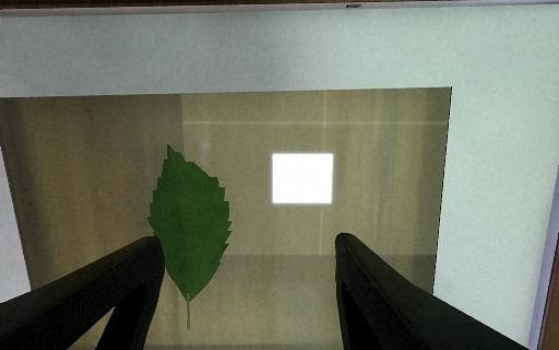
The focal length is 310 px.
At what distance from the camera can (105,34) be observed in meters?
0.127

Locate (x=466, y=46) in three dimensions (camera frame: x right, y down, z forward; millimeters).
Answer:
(78, -53, 128)

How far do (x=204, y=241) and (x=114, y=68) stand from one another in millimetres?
84

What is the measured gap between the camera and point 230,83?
0.131 meters

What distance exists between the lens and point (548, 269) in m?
0.145

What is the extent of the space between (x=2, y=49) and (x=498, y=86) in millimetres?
209

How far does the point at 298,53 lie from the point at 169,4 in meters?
0.054

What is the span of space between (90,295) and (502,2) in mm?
170

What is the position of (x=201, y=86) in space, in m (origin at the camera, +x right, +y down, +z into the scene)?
(-0.033, -0.038, 0.132)

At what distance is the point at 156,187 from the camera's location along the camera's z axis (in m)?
0.137

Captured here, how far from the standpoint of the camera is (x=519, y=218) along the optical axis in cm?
14.3

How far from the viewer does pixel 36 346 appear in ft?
0.164

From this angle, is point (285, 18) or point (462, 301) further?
point (462, 301)

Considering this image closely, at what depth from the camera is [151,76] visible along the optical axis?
0.429 ft

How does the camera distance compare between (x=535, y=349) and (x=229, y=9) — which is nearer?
(x=229, y=9)

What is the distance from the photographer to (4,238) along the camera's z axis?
14.6 cm
